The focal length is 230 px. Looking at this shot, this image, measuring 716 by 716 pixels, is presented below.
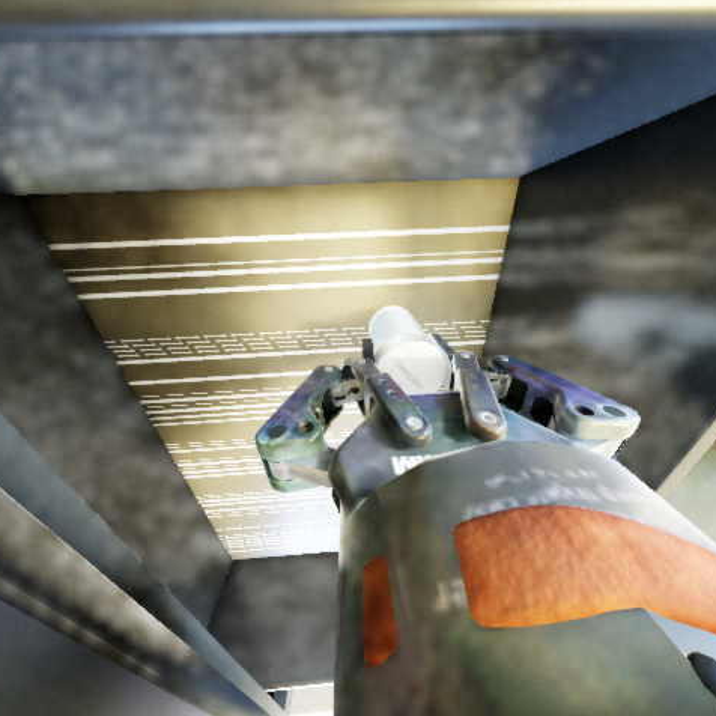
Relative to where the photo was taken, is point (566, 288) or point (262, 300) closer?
point (566, 288)

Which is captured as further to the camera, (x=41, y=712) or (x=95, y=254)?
(x=95, y=254)

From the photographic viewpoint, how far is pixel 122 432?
0.237 meters

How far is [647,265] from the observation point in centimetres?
10.5

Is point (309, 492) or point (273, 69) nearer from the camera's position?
point (273, 69)

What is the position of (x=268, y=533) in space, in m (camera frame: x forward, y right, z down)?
(0.370, -0.146, 0.291)

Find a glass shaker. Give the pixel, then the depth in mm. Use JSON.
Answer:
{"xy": [394, 325], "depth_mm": 159}

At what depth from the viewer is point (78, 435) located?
0.201 meters

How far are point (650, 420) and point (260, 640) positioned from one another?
1.645ft

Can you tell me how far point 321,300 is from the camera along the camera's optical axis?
0.720ft

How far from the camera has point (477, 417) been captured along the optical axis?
0.077 metres

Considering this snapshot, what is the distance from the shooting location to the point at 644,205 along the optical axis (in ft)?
0.349

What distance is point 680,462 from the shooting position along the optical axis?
3.68 inches

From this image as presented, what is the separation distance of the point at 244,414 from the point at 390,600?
0.907 ft

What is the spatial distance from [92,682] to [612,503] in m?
0.165

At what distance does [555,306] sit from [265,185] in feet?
0.735

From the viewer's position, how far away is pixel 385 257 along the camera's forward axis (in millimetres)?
206

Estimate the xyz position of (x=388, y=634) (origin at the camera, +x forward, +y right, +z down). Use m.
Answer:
(0.029, 0.004, 0.038)
